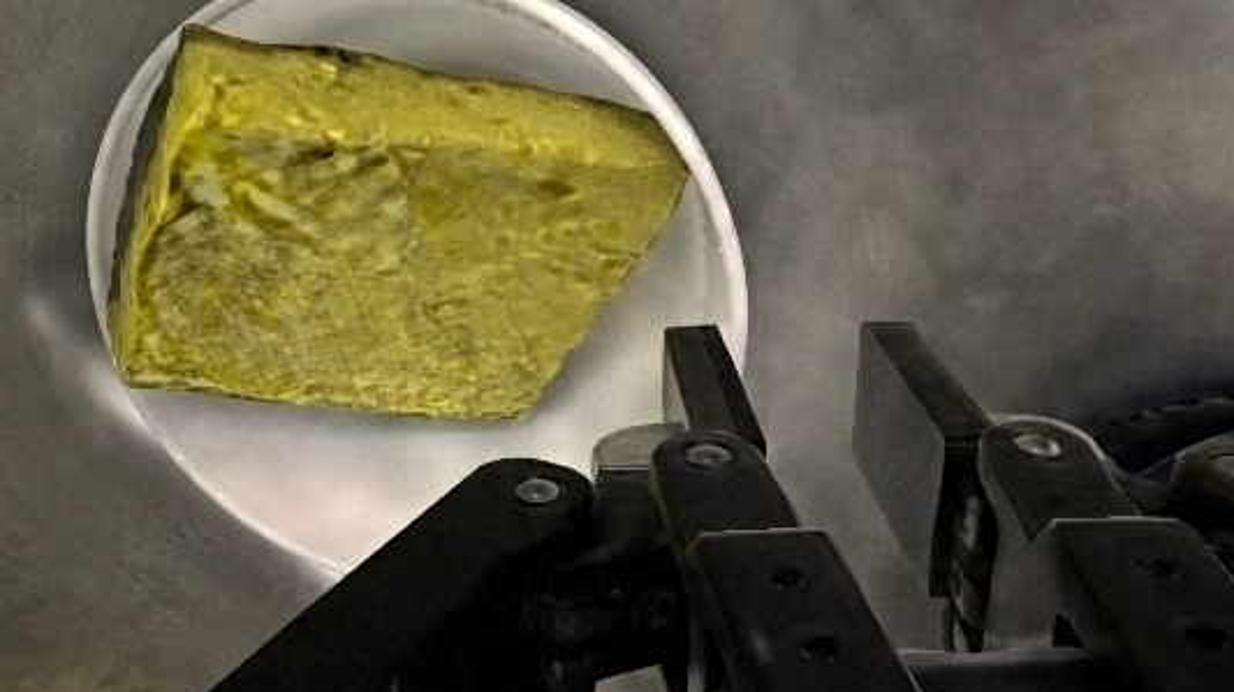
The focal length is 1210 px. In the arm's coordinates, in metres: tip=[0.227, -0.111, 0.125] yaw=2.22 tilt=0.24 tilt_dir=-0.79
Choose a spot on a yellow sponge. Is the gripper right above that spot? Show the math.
Yellow sponge: pixel (316, 156)
Where the gripper would land: (801, 223)
Gap right in the image ≈ -0.069 m
Gap up in the image ≈ 0.031 m
Image right, in the arm's axes = (cos(yaw), sin(yaw)) = (cos(2.22), sin(2.22)) = (-0.605, 0.797)
Image up, in the arm's axes = (-sin(yaw), cos(yaw)) = (-0.797, -0.605)
Move = gap right * image right + gap up * image up = -0.069 * (-0.605, 0.797) + 0.031 * (-0.797, -0.605) = (0.017, -0.074) m
New position = tip + move = (0.227, -0.111) + (0.017, -0.074) = (0.244, -0.185) m
Length of the move = sqrt(0.017^2 + (-0.074)^2) = 0.076 m
Lined up (within 0.02 m)? 0.076 >= 0.02, so no
